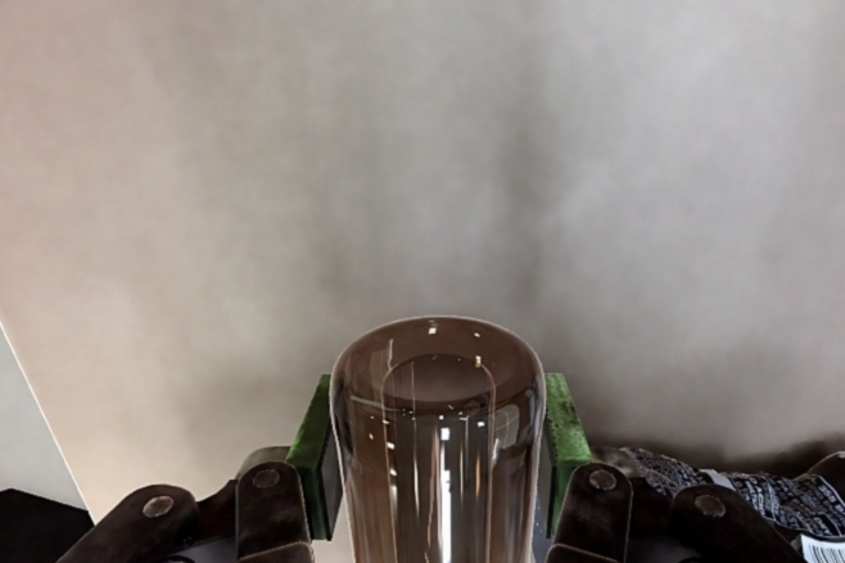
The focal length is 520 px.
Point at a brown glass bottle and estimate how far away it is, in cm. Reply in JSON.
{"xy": [461, 440], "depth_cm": 10.5}
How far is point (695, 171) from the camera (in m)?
0.144
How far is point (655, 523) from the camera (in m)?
0.099
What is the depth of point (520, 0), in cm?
12.5
